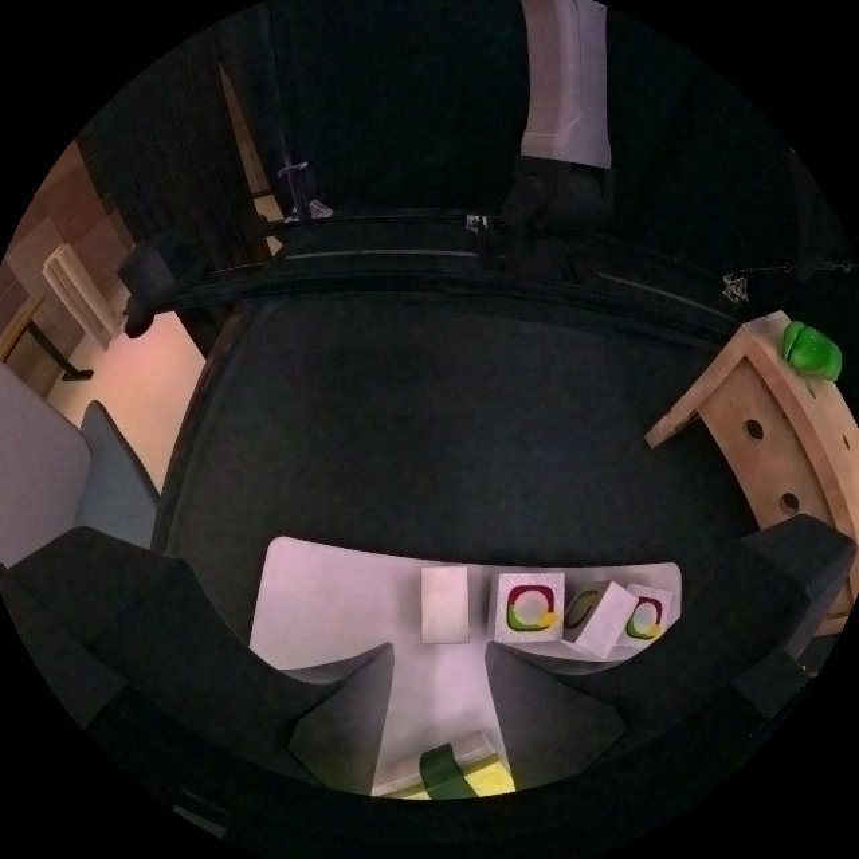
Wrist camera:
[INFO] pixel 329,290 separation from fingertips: 32.4 centimetres
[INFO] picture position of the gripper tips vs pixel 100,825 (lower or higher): higher
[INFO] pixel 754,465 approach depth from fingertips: 3.1 centimetres
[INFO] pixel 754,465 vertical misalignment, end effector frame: up 6.0 centimetres
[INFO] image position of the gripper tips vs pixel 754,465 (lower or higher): lower
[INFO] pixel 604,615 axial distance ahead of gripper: 1.4 centimetres
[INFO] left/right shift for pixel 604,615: right 8.0 centimetres
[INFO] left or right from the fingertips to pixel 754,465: right
